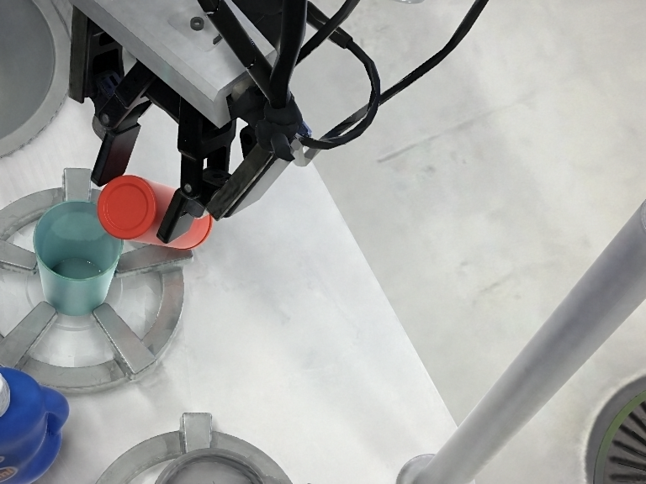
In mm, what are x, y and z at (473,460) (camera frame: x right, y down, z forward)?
(79, 116, 737)

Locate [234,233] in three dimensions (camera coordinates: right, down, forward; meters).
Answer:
(-0.056, -0.006, 0.877)

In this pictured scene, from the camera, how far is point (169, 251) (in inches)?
32.84

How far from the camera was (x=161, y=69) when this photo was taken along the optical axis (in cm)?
57.6

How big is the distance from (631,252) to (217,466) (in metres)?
0.297

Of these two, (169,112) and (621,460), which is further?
(621,460)

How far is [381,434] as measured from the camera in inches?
32.99

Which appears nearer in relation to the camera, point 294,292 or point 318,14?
point 318,14

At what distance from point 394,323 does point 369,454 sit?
8.7 centimetres

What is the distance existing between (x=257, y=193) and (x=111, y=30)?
148 mm

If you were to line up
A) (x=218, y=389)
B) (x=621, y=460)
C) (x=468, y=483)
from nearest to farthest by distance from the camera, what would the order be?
(x=468, y=483), (x=218, y=389), (x=621, y=460)

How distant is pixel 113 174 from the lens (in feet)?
2.508

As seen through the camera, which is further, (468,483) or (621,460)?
(621,460)

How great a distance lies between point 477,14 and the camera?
63.0cm

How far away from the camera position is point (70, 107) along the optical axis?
0.892 m

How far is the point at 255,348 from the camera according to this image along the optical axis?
2.776 feet

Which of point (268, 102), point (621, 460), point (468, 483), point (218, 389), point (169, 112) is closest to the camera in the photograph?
point (268, 102)

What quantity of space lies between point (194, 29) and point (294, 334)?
31.6cm

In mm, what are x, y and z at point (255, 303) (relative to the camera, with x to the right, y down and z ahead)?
(-42, 38, 859)

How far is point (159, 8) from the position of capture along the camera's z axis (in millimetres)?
577

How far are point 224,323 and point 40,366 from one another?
0.114 m

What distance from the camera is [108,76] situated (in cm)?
73.8

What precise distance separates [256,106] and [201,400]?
30.7 centimetres
